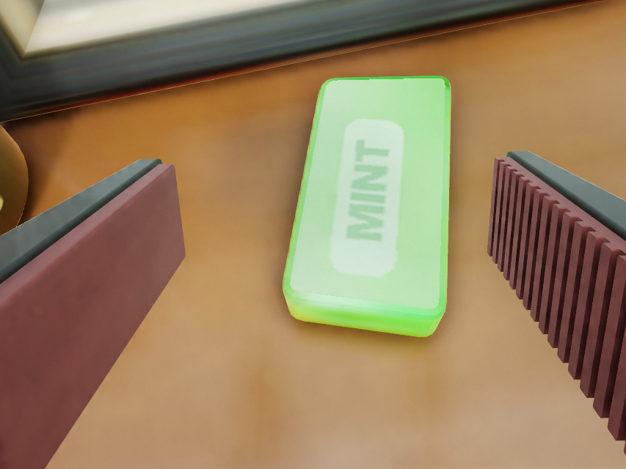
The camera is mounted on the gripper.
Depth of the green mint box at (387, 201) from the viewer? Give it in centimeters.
Approximately 16.9 centimeters.

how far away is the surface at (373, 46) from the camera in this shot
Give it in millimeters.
Approximately 219 millimeters.

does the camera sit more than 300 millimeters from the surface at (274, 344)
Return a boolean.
False

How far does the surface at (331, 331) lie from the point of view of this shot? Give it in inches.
Approximately 6.9 inches.

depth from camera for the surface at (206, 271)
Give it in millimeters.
Approximately 188 millimeters.

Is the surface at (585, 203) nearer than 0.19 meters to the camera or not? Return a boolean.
True

